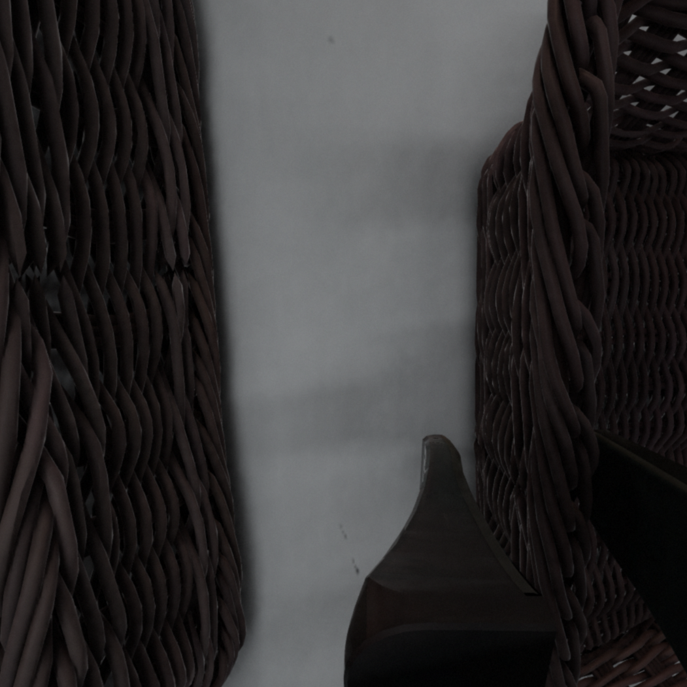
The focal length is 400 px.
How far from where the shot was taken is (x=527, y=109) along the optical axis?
108mm

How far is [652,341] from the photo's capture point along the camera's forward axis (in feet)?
0.552

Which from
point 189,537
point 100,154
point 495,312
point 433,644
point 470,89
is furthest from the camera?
point 470,89

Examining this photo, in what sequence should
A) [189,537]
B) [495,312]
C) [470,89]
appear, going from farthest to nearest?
[470,89] > [495,312] > [189,537]

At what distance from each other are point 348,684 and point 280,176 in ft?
0.456

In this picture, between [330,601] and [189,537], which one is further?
[330,601]

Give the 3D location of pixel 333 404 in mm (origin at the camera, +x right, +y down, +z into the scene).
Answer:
(-4, 24, 152)

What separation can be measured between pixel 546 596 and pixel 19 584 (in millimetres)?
114

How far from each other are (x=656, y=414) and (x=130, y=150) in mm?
219

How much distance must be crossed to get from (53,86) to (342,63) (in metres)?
0.098

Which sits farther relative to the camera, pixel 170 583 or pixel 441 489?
pixel 170 583

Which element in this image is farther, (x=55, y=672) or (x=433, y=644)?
(x=55, y=672)

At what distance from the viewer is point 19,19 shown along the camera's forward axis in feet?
0.246

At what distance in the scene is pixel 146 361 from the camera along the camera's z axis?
0.104 metres

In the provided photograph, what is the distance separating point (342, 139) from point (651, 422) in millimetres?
178

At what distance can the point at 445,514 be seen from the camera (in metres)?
0.074

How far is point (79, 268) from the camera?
9.0 cm

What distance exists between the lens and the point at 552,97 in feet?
0.290

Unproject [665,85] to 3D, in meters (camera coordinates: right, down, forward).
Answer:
(0.108, -0.086, 0.135)

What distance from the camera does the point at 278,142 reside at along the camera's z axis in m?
0.141

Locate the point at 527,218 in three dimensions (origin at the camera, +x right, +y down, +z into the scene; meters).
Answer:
(0.051, -0.034, 0.110)

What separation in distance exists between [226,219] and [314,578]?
0.139m

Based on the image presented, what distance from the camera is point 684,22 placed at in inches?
4.45
